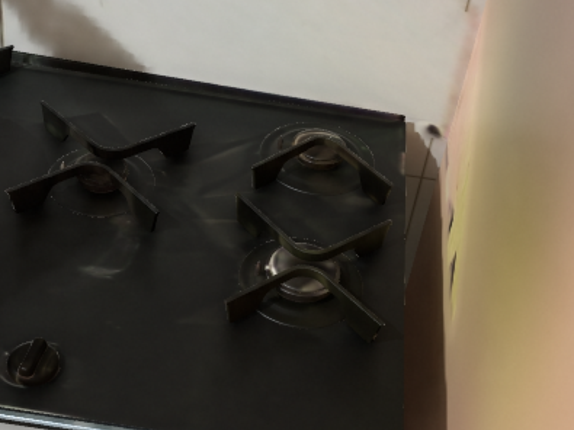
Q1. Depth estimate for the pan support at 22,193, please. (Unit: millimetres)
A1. roughly 1237 mm

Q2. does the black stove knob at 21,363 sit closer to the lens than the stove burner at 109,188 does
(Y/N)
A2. Y

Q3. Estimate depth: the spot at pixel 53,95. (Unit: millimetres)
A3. roughly 1437 mm

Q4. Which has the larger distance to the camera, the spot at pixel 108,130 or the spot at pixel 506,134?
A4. the spot at pixel 108,130

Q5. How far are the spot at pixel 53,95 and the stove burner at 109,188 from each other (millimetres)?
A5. roughly 227 mm

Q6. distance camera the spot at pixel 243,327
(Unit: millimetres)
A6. roughly 1160 mm

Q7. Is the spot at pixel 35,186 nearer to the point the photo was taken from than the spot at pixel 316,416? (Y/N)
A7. N

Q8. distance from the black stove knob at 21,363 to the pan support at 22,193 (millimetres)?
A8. roughly 249 mm

